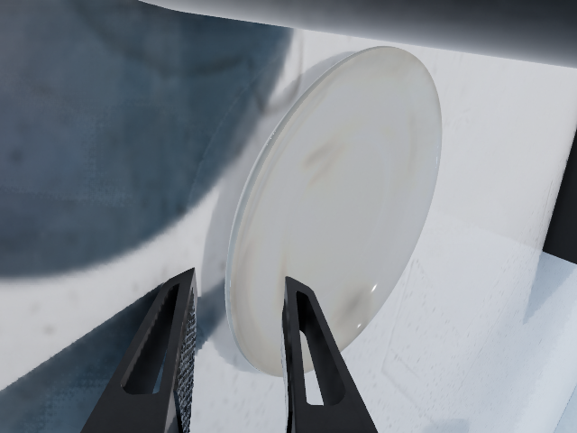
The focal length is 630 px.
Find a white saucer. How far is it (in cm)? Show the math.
Position in the image: (324, 216)
Opposite edges: (258, 370), (406, 50)
Size in the image = sqrt((406 - 258)^2 + (370 - 50)^2) = 353 px
Physical size: about 11.2 cm
Depth = focal length * physical size / size in the image = 630 * 11.2 / 353 = 20.0 cm
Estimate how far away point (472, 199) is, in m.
0.320
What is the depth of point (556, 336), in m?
0.626
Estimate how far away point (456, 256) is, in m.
0.332
